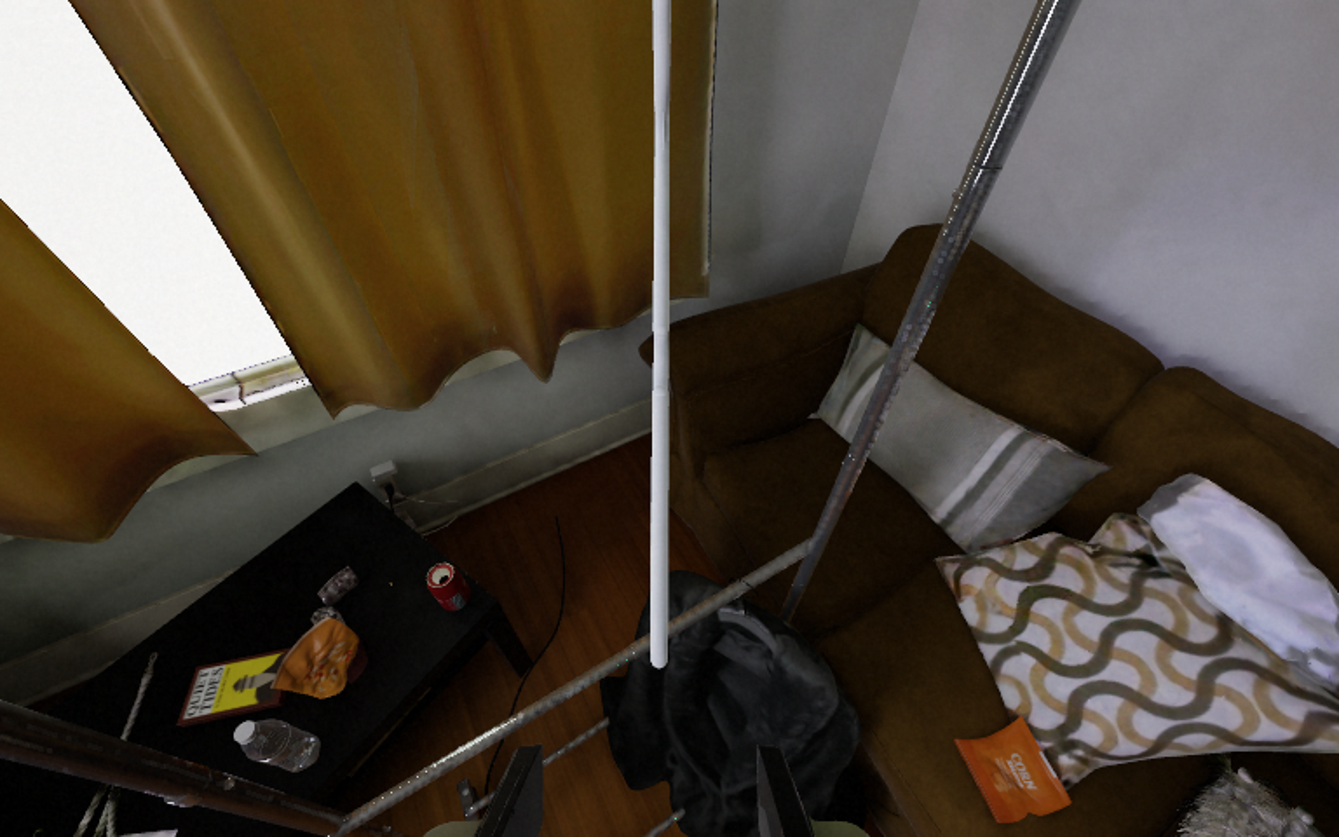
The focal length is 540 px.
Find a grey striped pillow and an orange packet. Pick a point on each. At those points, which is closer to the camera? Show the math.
Grey striped pillow: at (1005, 490), depth ≈ 119.1 cm
Orange packet: at (1015, 764), depth ≈ 96.1 cm
Compare the depths: 96.1 < 119.1
Closer: orange packet
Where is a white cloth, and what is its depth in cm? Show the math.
Position in the image: (1296, 621)
Edges: (1223, 613), (1297, 546)
Size in the image = √((1297 - 1223)² + (613 - 546)²) = 100 px
Actual size ≈ 16.1 cm
Distance = focal length × actual size / size in the image = 540 × 16.1 / 100 = 86.9 cm
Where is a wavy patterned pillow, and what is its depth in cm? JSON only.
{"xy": [1074, 611], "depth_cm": 98.8}
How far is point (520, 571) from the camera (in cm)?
172.9
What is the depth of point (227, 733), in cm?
103.2
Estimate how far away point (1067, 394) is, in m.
1.22
